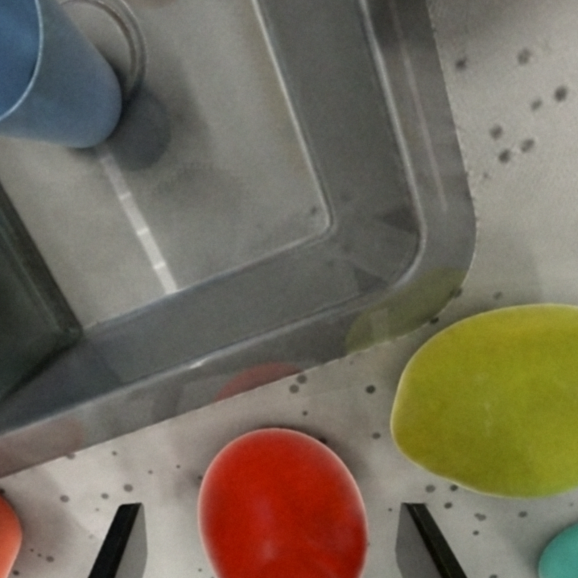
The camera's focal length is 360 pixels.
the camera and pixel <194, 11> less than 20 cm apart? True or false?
true
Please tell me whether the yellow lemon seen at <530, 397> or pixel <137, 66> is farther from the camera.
pixel <137, 66>
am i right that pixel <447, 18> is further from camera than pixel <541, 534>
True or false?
false
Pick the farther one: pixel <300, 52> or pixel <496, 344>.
pixel <300, 52>
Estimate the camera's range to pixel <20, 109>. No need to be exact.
9 cm
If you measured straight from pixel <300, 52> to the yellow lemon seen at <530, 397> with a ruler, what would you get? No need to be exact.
12 cm
